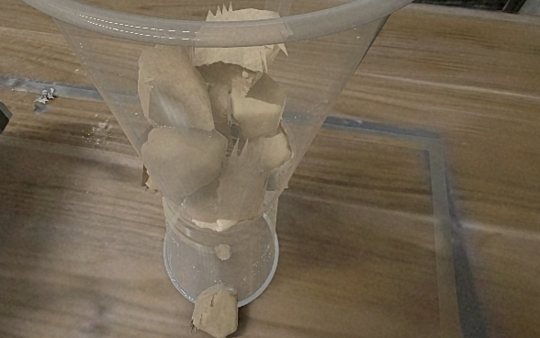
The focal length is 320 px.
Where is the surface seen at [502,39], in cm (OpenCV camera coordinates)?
(29.8, -17.9, 46.3)

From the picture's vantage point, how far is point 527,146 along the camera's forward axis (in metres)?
0.37

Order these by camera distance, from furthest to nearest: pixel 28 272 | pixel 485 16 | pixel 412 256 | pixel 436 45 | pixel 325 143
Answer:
1. pixel 485 16
2. pixel 436 45
3. pixel 325 143
4. pixel 412 256
5. pixel 28 272

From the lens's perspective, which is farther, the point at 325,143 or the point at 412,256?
the point at 325,143

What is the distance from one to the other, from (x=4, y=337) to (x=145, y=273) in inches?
4.11

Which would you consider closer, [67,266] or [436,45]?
[67,266]

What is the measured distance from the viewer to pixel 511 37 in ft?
1.53

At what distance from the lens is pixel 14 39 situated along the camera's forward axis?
14.11 inches

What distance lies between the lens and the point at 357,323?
0.871 feet

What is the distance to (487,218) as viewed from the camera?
0.33 m

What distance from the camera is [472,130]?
0.37 meters

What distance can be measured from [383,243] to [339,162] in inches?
3.19

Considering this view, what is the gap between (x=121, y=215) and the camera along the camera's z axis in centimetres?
27.3

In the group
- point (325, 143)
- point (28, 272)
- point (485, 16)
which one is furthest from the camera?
point (485, 16)

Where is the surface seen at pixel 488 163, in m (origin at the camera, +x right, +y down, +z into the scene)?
(0.203, -0.013, 0.355)

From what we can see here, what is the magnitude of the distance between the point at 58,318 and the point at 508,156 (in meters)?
0.43

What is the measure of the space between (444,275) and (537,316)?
63 mm

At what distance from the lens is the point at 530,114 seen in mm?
397

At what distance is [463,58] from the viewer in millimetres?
435

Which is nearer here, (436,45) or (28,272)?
(28,272)

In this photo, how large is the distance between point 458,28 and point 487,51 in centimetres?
5.0

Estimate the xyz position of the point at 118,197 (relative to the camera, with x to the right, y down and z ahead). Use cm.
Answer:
(-14.2, 2.4, 28.0)

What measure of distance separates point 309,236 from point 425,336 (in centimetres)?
10.0
